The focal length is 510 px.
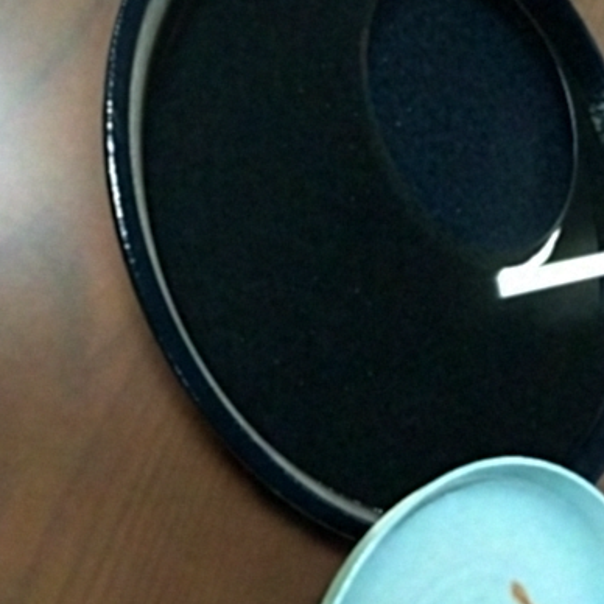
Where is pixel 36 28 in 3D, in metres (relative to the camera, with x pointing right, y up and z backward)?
(-0.109, 0.105, -0.222)

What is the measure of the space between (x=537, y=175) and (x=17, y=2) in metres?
0.304

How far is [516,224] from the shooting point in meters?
0.348

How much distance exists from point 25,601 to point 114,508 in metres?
0.045

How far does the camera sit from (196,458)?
0.682 ft

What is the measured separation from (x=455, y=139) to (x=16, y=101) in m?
0.236

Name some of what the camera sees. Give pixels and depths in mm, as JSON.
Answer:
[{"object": "round black tray", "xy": [321, 19], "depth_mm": 284}]

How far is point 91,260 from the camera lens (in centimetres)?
20.8

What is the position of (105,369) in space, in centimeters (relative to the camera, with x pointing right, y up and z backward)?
(-8.1, -2.9, -19.9)

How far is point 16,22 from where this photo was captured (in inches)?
8.61

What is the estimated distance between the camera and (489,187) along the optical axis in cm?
34.2

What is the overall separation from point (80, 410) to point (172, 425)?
0.124ft

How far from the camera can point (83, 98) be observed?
225mm

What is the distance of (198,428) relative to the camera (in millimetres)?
212

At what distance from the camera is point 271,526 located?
217 mm
